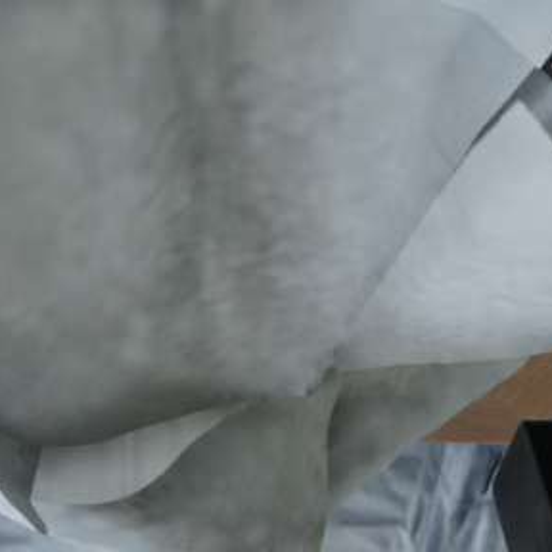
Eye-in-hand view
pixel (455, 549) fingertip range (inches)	17.2
